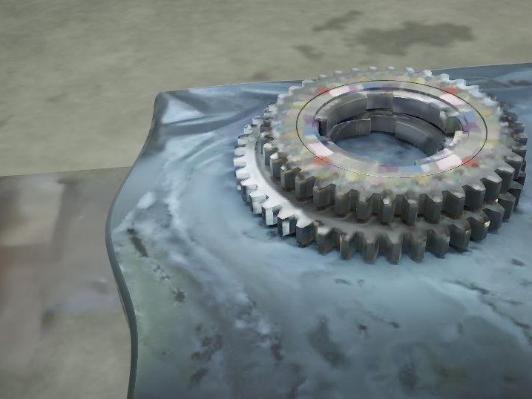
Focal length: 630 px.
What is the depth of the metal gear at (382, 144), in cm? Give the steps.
Actual size ≈ 9.2 cm
Edges: (260, 144), (525, 144)
Size in the image = 525 − 260 = 265 px
Distance = focal length × actual size ÷ size in the image = 630 × 9.2 ÷ 265 = 21.9 cm
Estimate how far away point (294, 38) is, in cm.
201.6
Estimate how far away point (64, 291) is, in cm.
118.6
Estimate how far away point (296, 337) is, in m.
0.182
